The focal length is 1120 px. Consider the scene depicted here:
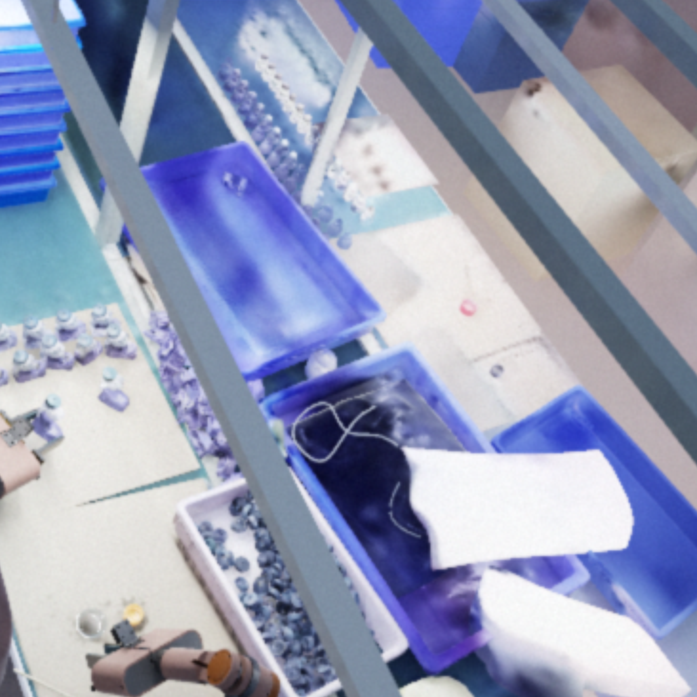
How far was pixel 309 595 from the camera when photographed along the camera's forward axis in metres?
1.33

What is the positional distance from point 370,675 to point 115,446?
36.83 inches

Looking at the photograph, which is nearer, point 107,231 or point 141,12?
point 107,231

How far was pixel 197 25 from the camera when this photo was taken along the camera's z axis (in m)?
2.97

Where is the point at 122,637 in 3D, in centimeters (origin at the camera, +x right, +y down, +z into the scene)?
(-33.4, 42.2, 169.4)

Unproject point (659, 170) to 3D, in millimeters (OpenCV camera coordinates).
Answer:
(567, -326, 2037)

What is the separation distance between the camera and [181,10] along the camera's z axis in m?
2.99

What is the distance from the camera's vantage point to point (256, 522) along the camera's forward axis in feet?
6.73

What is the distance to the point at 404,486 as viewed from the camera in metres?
2.17

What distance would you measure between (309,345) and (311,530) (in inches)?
37.72

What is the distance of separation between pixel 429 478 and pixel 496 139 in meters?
1.01

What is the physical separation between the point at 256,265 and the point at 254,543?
2.245 feet

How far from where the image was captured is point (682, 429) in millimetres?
1113

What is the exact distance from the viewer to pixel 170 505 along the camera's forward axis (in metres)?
2.05

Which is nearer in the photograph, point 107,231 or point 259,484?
point 259,484

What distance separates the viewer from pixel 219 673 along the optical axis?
154.9 cm

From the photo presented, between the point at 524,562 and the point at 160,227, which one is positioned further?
the point at 524,562
